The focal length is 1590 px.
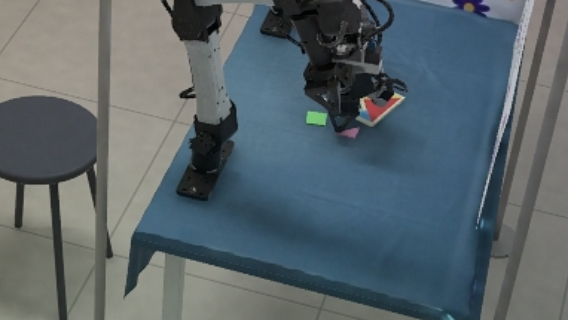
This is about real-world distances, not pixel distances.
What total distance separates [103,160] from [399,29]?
3.512ft

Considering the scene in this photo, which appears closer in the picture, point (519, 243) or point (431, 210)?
point (519, 243)

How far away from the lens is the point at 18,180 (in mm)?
3702

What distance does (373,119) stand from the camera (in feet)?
11.49

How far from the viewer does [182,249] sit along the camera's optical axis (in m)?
3.13

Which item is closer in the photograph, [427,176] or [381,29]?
[381,29]

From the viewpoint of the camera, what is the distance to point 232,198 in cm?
326.6

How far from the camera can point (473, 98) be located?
3607 mm

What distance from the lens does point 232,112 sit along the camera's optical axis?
10.583ft

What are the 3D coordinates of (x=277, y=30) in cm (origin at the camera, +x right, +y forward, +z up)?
(-1.6, 372.0, 30.3)

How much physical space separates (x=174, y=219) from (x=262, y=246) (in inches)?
7.45

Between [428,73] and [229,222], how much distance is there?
717mm

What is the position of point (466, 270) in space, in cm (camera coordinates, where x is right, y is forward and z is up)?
(36.3, 316.2, -21.9)

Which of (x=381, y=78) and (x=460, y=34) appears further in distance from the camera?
(x=460, y=34)

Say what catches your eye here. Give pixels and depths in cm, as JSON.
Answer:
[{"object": "stool", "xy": [23, 131], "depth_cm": 381.7}]

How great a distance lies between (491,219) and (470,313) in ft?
0.95

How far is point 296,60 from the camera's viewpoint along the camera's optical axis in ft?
12.02

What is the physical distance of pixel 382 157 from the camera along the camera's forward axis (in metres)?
3.42
